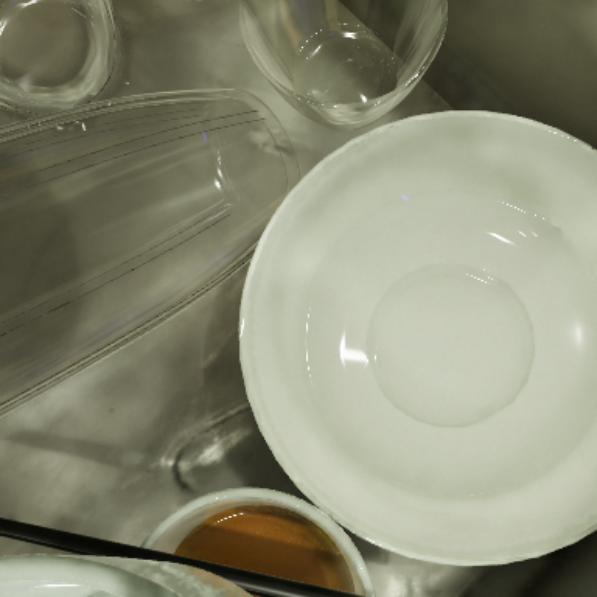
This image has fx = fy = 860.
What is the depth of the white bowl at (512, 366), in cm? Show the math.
Physical size ≈ 16.7 cm
Opposite edges: (470, 110), (470, 565)
Size in the image = 565 - 110 = 455 px
Distance = focal length · physical size / size in the image = 860 · 16.7 / 455 = 31.6 cm
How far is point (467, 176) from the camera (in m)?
0.352
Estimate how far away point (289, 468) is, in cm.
30.1
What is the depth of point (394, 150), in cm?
33.6
